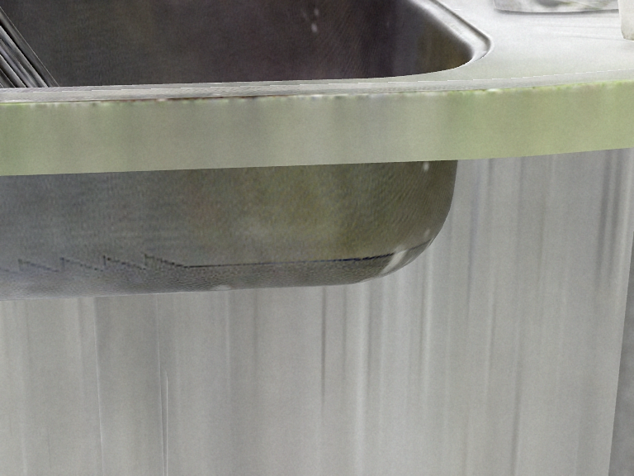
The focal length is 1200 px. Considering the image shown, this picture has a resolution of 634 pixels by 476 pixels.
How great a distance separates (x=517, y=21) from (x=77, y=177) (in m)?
0.271

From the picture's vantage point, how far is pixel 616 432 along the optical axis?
3.557 ft

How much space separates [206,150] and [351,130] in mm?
61

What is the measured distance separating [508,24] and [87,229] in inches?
10.45

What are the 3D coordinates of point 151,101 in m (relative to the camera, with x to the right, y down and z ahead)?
(-0.067, -0.055, 0.485)

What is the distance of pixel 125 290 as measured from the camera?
24.31 inches

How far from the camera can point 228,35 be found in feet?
2.914

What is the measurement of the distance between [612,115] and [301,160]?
0.134 meters

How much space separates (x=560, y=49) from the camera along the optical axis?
607mm

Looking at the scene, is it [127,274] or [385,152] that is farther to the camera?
[127,274]

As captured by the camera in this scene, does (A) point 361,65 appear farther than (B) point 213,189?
Yes

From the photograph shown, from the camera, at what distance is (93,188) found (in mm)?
576

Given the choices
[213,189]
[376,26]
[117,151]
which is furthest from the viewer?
[376,26]

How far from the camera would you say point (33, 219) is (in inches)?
22.79

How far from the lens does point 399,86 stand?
50.6cm

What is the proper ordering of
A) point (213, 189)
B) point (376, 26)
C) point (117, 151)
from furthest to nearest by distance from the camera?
point (376, 26) → point (213, 189) → point (117, 151)

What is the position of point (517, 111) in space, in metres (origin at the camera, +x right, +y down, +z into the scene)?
(0.084, -0.053, 0.505)

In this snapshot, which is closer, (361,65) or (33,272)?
(33,272)

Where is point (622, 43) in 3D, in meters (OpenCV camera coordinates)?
(0.156, -0.100, 0.614)

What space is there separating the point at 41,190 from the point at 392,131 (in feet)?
0.590

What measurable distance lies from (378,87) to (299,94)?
0.035 meters

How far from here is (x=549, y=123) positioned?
508 millimetres

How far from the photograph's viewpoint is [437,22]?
0.722m
